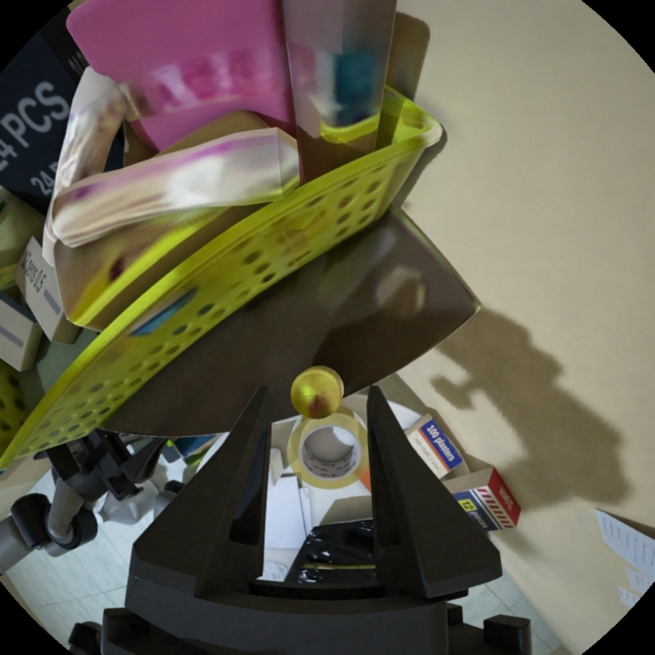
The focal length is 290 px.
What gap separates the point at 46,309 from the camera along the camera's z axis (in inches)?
3.41

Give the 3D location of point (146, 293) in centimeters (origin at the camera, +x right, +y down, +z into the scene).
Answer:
(-5.4, -1.0, 7.3)

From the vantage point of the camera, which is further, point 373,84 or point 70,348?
point 70,348

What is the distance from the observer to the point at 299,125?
103mm

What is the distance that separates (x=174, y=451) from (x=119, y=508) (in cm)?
28.5

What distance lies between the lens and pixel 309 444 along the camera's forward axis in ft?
1.27

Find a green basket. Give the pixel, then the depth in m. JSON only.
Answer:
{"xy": [289, 236], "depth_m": 0.106}

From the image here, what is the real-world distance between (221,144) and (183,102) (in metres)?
0.05

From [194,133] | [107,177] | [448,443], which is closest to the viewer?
[107,177]

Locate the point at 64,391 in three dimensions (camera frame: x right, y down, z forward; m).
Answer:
(-0.092, 0.022, 0.069)

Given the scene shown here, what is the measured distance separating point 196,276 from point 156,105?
78 mm

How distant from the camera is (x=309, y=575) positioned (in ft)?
0.99

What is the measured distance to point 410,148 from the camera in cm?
8.5

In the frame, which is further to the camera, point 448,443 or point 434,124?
point 448,443

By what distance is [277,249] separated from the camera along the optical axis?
110 mm

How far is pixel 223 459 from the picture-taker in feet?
0.23

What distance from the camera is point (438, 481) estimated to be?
0.06m

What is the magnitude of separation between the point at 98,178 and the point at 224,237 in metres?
0.05
